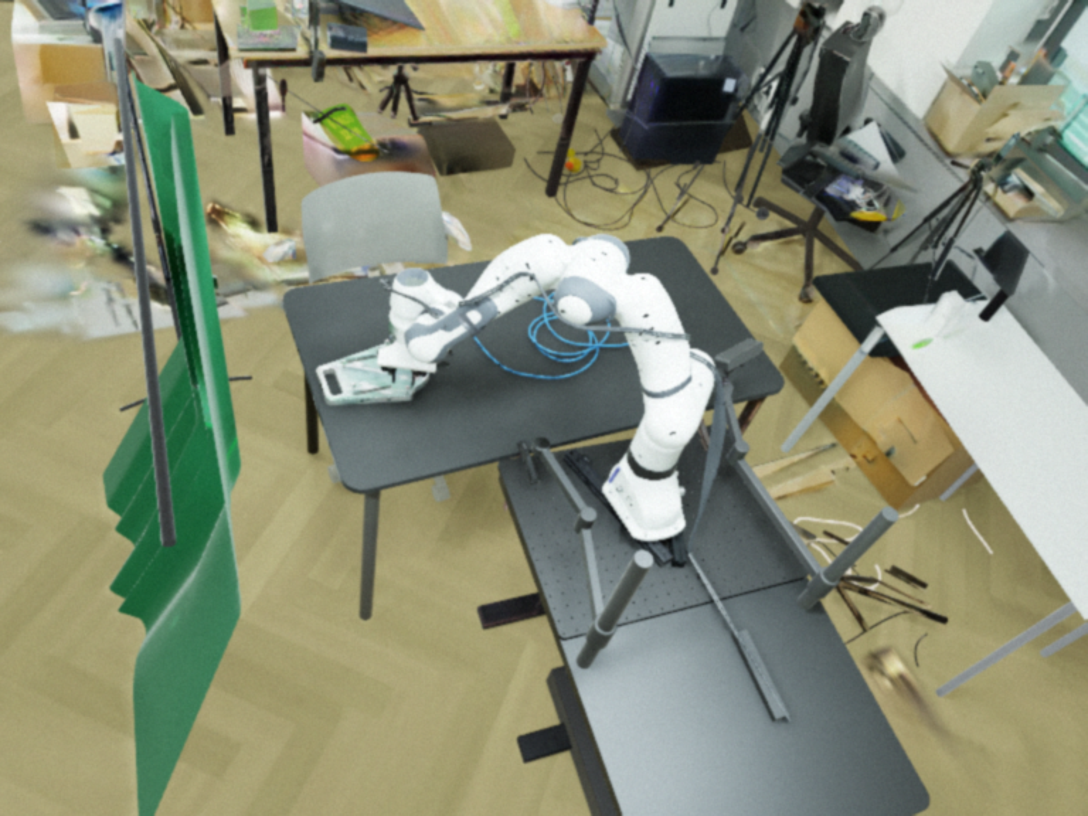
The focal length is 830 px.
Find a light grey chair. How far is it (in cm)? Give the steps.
Position in the image: (346, 210)
Edge pixels: (377, 173), (390, 263)
Apparent span = √((390 − 377)² + (263 − 173)²) = 91 px
Physical span ≈ 29.0 cm
Depth = focal length × physical span ÷ apparent span = 830 × 29.0 ÷ 91 = 264.5 cm
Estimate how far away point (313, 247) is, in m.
2.507
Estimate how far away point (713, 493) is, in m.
2.085
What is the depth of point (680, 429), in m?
1.644
